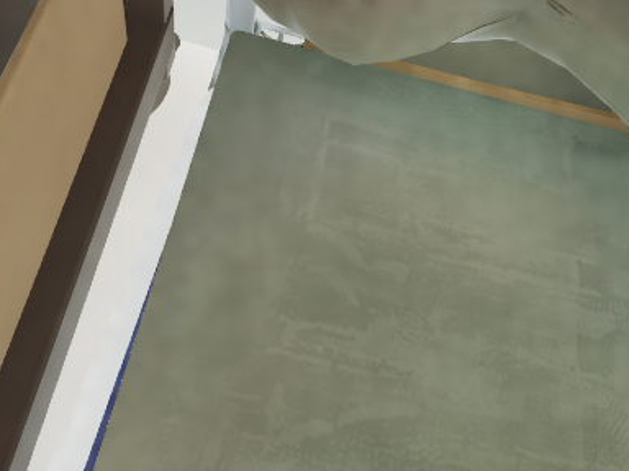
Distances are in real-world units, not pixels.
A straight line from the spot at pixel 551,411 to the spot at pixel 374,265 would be 8.9 centimeters long.
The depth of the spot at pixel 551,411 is 25.3 centimeters.
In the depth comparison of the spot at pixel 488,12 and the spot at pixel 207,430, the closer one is the spot at pixel 207,430.
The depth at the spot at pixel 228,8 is 54.6 centimeters.
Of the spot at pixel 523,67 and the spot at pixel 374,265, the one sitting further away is the spot at pixel 523,67.
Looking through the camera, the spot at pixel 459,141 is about 29.7 centimeters away.
